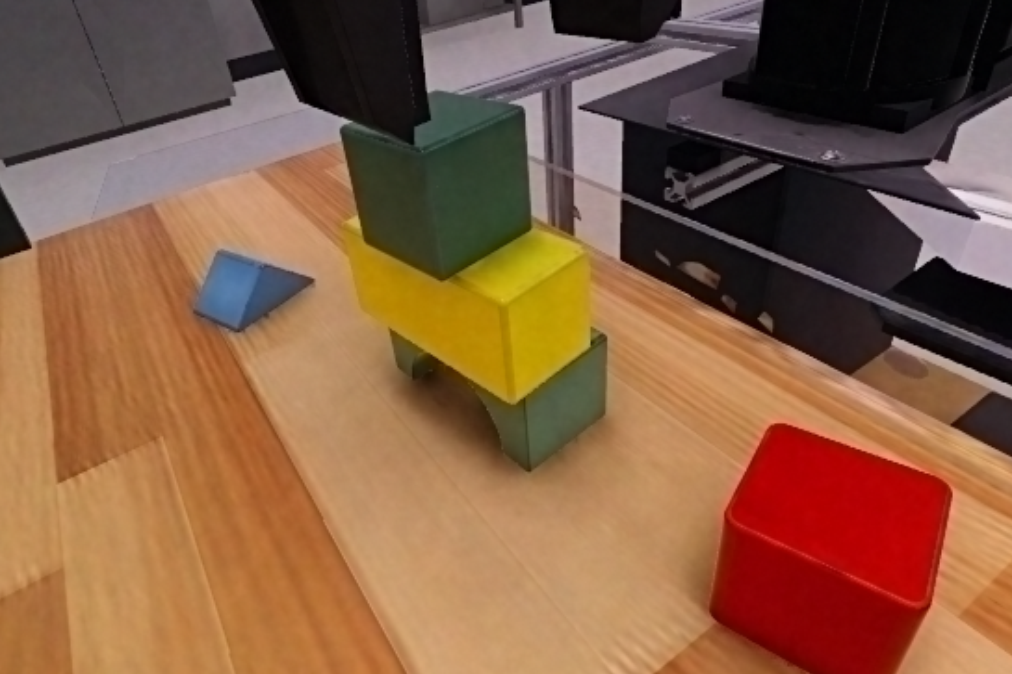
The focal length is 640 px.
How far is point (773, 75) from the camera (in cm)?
29.7
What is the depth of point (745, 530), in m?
0.107
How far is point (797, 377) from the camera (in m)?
0.176
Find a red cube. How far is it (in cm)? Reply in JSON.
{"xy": [817, 589], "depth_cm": 10.3}
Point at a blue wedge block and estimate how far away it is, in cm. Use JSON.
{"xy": [253, 296], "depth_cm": 23.3}
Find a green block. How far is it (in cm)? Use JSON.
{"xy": [437, 192], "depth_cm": 12.5}
